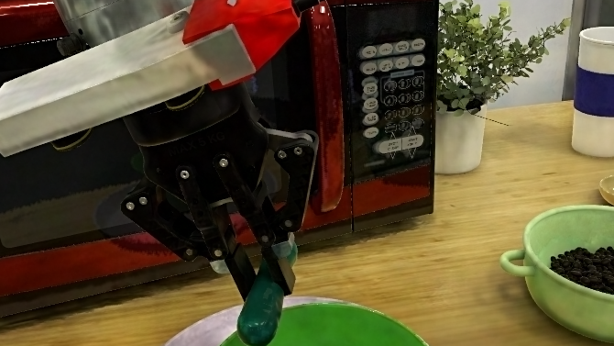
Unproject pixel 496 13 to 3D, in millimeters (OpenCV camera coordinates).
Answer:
(314, -264, 1016)

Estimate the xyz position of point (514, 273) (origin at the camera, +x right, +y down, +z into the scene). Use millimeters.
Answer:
(182, 88, 535)

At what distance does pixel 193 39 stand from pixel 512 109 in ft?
2.796

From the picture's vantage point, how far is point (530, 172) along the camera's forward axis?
80.1 cm

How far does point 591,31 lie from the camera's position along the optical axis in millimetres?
823

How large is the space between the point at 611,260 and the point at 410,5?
311 millimetres

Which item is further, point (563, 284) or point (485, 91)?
point (485, 91)

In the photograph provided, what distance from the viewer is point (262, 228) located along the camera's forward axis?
38.0cm

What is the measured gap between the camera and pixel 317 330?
18.32 inches

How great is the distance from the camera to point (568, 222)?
0.612m

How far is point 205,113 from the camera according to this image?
13.26 inches

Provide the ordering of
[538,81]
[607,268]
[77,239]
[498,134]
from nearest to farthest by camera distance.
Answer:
[77,239] → [607,268] → [498,134] → [538,81]

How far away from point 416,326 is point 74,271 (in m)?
0.313

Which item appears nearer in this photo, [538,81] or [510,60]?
[510,60]

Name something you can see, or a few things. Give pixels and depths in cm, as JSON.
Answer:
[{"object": "light green bowl", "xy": [553, 296], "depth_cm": 51.7}, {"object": "teal green rod", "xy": [268, 295], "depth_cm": 38.2}, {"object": "potted green plant", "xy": [453, 139], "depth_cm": 78.0}, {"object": "white cup", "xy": [601, 83], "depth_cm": 78.1}]

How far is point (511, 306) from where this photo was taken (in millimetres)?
558

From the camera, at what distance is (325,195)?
579mm

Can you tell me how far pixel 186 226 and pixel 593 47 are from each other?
0.604 m
